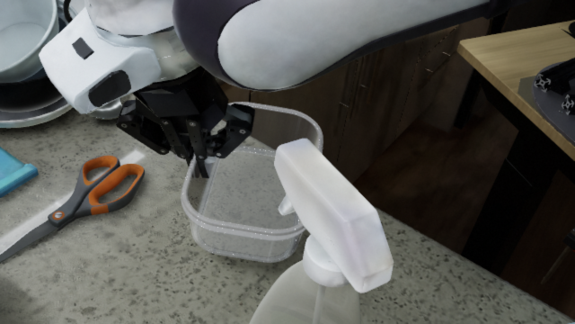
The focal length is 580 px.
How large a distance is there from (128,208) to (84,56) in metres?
0.264

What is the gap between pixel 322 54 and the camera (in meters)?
0.319

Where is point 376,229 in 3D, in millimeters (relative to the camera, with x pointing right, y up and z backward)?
(46, -35, -299)

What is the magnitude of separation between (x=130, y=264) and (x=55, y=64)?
0.243 m

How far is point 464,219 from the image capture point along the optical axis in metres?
1.879

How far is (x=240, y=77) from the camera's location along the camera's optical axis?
0.324 metres

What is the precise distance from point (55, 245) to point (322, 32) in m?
0.420

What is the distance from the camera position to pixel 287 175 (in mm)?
324

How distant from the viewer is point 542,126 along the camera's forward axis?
0.925m

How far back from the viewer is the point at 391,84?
1.642 m

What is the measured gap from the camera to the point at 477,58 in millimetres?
1035

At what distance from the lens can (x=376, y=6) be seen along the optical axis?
0.307 m

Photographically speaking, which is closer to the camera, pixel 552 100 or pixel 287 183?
pixel 287 183

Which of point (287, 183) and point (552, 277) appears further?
point (552, 277)

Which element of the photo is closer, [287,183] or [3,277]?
[287,183]

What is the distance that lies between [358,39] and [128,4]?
161 mm

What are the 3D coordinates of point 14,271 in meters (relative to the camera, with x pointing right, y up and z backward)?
(-0.268, -0.107, -0.574)
